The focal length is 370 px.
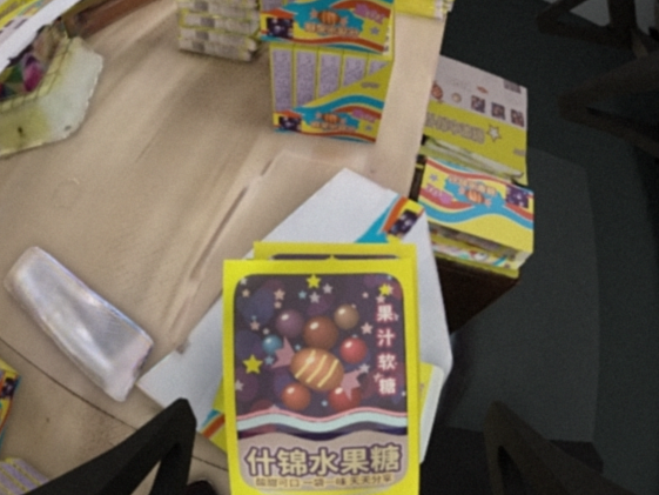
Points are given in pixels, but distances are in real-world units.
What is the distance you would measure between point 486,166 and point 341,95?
13.13 inches

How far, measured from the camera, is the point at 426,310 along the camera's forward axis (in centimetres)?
38.6

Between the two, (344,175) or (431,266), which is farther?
(344,175)

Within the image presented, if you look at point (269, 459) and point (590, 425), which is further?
point (590, 425)

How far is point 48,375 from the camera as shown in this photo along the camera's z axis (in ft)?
1.148

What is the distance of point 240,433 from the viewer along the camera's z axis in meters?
0.171

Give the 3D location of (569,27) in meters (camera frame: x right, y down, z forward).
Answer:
(0.170, -0.153, 0.194)

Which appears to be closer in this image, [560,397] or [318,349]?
[318,349]

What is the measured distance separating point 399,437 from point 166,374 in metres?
0.261

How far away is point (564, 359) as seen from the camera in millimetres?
1100

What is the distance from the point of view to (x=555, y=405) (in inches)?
40.47

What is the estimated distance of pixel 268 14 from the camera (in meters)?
0.368

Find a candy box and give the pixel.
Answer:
(282, 378)

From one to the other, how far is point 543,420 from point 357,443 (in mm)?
1178

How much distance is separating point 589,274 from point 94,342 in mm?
1581

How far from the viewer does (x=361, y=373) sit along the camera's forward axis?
0.180m

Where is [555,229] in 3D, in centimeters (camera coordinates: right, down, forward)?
(92.0, -5.6, 133.9)

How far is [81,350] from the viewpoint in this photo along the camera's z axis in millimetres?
355
